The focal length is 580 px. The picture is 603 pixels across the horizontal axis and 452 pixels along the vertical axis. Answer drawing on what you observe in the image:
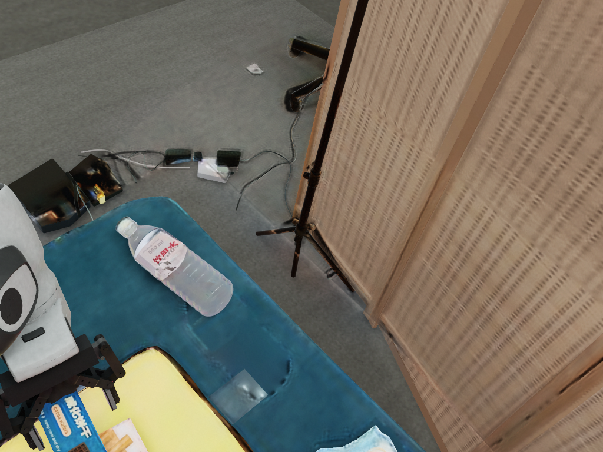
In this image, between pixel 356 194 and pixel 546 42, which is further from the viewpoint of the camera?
pixel 356 194

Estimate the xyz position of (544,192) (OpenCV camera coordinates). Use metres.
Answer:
(0.441, -0.061, 1.045)

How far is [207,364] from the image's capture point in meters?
0.90

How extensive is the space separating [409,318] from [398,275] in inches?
4.83

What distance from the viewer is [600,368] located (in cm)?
100.4

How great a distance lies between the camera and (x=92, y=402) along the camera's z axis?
2.735ft

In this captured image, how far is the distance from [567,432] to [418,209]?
59.5 cm

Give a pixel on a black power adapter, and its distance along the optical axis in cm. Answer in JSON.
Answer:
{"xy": [234, 158], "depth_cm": 213.9}

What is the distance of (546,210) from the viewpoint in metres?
1.05

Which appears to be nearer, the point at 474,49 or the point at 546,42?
the point at 546,42

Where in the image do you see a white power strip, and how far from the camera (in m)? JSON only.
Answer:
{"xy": [208, 170], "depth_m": 2.130}

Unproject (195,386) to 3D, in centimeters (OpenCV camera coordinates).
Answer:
(-16.0, 24.3, 87.1)

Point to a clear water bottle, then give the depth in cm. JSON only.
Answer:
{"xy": [205, 287], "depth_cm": 90.9}

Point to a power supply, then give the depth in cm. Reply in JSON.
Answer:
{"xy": [171, 159], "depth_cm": 213.8}

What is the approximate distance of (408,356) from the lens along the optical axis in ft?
5.45

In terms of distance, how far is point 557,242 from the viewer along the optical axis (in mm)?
1040

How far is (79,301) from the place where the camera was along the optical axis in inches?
36.77

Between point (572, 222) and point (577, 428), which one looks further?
point (577, 428)

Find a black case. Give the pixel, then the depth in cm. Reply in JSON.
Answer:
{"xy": [45, 189], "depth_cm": 194.5}

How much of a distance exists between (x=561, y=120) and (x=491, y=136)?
0.18 meters

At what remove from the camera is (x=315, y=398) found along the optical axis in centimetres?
89.3

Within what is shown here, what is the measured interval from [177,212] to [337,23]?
699 millimetres
